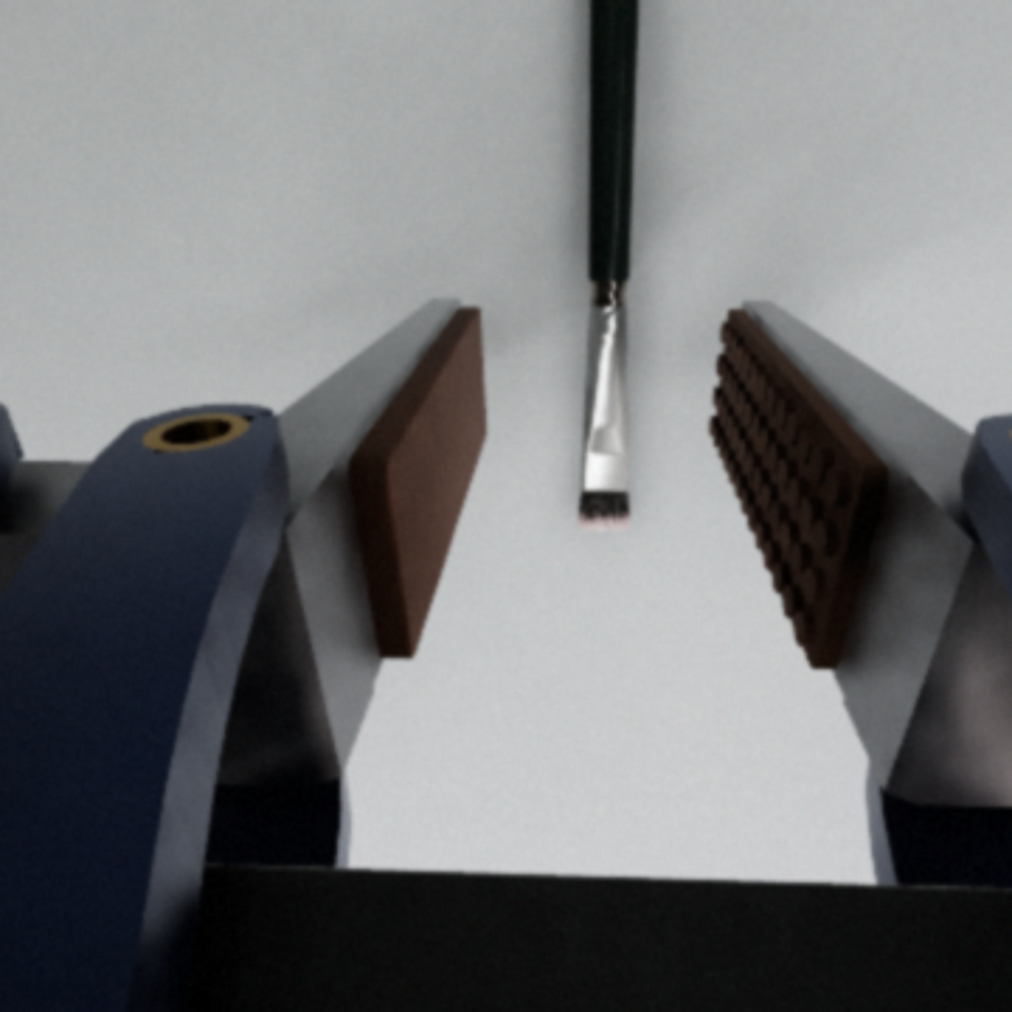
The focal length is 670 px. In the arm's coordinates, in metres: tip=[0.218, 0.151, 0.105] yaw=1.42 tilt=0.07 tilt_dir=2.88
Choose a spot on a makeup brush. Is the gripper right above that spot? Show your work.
Makeup brush: pixel (608, 397)
Where the gripper would land: (595, 348)
Gap right in the image ~ 0.002 m
Gap up in the image ~ -0.009 m
Image right, in the arm's axes = (cos(yaw), sin(yaw)) = (cos(1.42), sin(1.42)) = (0.150, 0.989)
Image up, in the arm's axes = (-sin(yaw), cos(yaw)) = (-0.989, 0.150)
Move = gap right * image right + gap up * image up = 0.002 * (0.150, 0.989) + (-0.009) * (-0.989, 0.150) = (0.009, 0.001) m
New position = tip + move = (0.218, 0.151) + (0.009, 0.001) = (0.227, 0.152) m
Length of the move = sqrt(0.009**2 + 0.001**2) = 0.009 m
Lined up (within 0.02 m)? 0.009 < 0.02, so yes
